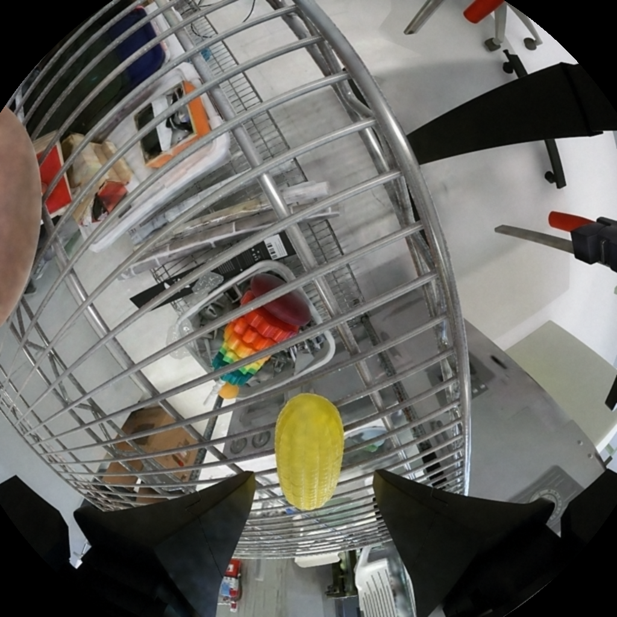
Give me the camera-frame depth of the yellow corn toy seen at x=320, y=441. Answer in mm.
Around 87 millimetres.

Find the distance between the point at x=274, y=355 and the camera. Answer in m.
The point at x=274, y=355 sits about 0.649 metres away.

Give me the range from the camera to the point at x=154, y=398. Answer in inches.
The depth is 4.2 inches.

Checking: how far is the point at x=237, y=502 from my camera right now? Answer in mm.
It's 70 millimetres away.

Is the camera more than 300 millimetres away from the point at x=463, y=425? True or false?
False

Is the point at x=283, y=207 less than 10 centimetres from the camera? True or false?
True

